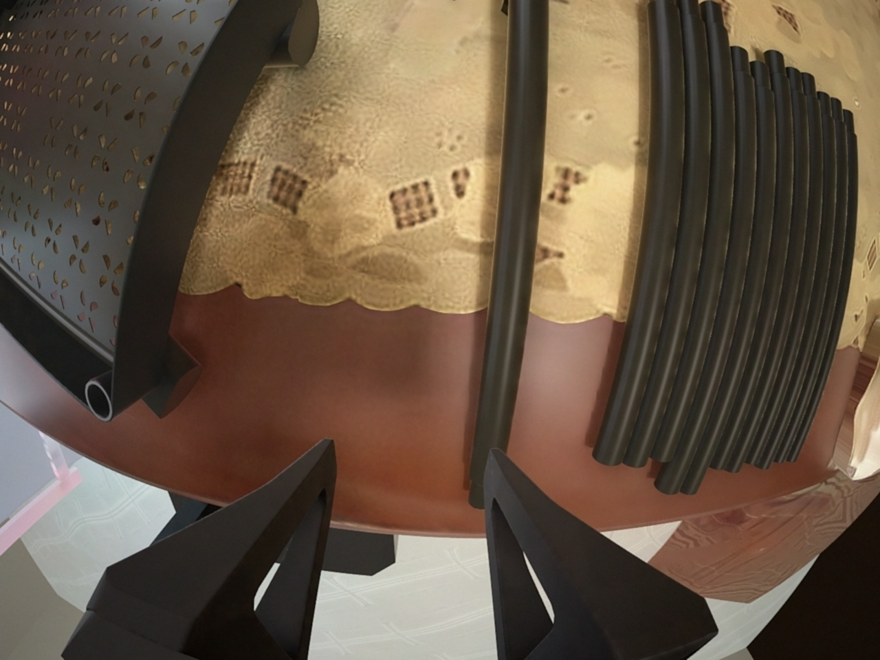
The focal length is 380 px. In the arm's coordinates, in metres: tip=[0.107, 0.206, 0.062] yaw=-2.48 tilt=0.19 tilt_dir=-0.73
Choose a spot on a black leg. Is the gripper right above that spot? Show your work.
Black leg: at (504, 317)
Going straight down, the gripper lands at: (420, 379)
Error right in the picture ≈ 0.031 m
Error up in the picture ≈ 0.035 m
Picture right, in the arm's axes = (cos(yaw), sin(yaw)) = (cos(-2.48), sin(-2.48)) = (-0.789, -0.614)
Picture up, in the arm's axes = (-sin(yaw), cos(yaw)) = (0.614, -0.789)
Move = error right · picture right + error up · picture up = 0.031 · (-0.789, -0.614) + 0.035 · (0.614, -0.789) = (-0.003, -0.047) m
Target = tip + move = (0.107, 0.206) + (-0.003, -0.047) = (0.104, 0.159) m
Distance to move = √((-0.003)² + (-0.047)²) = 0.047 m
Lined up (within 0.02 m)? 0.047 ≥ 0.02, so no
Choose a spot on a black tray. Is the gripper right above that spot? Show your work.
Black tray: at (166, 365)
Going straight down, the gripper lands at: (420, 379)
Error right in the picture ≈ -0.115 m
Error up in the picture ≈ 0.006 m
Picture right, in the arm's axes = (cos(yaw), sin(yaw)) = (cos(-2.48), sin(-2.48)) = (-0.789, -0.614)
Picture up, in the arm's axes = (-sin(yaw), cos(yaw)) = (0.614, -0.789)
Move = error right · picture right + error up · picture up = -0.115 · (-0.789, -0.614) + 0.006 · (0.614, -0.789) = (0.094, 0.066) m
Target = tip + move = (0.107, 0.206) + (0.094, 0.066) = (0.201, 0.272) m
Distance to move = √(0.094² + 0.066²) = 0.115 m
Lined up (within 0.02 m)? 0.115 ≥ 0.02, so no
